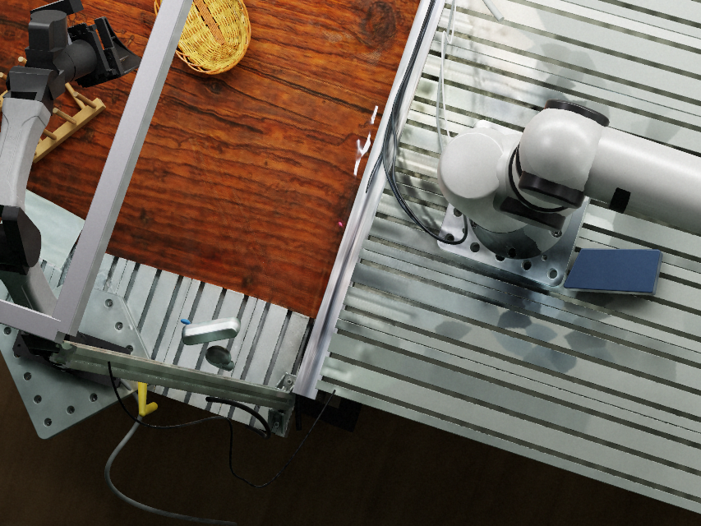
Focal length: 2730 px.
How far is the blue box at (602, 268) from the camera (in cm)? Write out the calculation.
True span ≈ 13.9 cm
Edges: (572, 267), (659, 272)
Apparent span = √((659 - 572)² + (272 - 267)²) = 87 px
Distance = focal length · true span / apparent span = 2730 · 13.9 / 87 = 436.2 cm
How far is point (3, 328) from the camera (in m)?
4.62
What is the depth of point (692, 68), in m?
4.36
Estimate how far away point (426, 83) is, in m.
4.45
